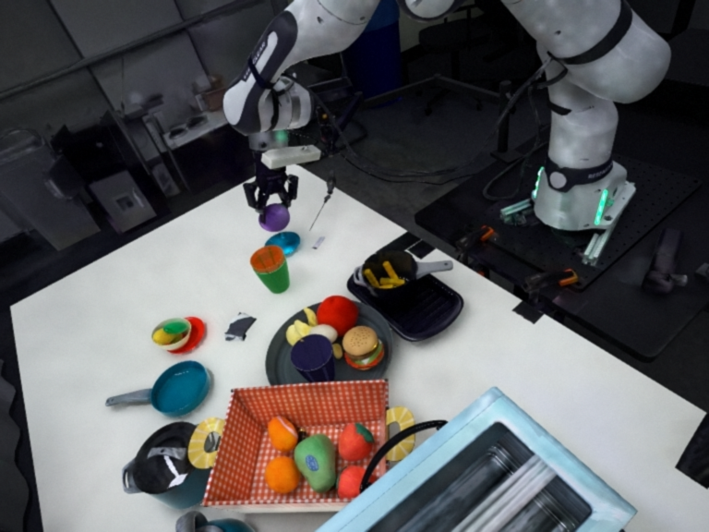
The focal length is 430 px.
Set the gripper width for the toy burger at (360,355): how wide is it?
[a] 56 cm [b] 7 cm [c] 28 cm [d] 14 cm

b

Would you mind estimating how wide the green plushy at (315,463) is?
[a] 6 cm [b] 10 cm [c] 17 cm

a

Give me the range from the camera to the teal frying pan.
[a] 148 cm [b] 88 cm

b

